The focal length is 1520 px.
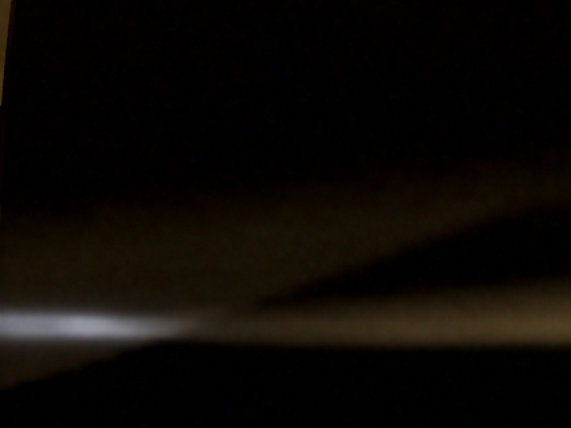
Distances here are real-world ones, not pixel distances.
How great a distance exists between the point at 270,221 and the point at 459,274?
0.015 meters

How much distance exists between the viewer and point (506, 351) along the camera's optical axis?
0.116m

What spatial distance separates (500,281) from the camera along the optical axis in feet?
0.380

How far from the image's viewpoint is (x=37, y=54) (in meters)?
0.120

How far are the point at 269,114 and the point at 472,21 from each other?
18mm

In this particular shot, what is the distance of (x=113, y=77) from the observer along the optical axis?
11.9 centimetres

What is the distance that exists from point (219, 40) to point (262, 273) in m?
0.019

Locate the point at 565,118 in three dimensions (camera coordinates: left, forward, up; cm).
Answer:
(-2.2, 11.8, 0.7)

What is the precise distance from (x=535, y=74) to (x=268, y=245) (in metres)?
0.025

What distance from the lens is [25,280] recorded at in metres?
0.115

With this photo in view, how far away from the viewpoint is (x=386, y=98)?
11.9cm

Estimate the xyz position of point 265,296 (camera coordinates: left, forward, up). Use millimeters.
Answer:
(2, 116, -6)

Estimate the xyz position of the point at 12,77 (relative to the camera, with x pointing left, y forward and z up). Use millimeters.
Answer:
(21, 119, 11)

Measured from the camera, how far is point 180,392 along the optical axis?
0.116m

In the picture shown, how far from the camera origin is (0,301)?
115 mm

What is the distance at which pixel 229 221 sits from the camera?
11.6 cm
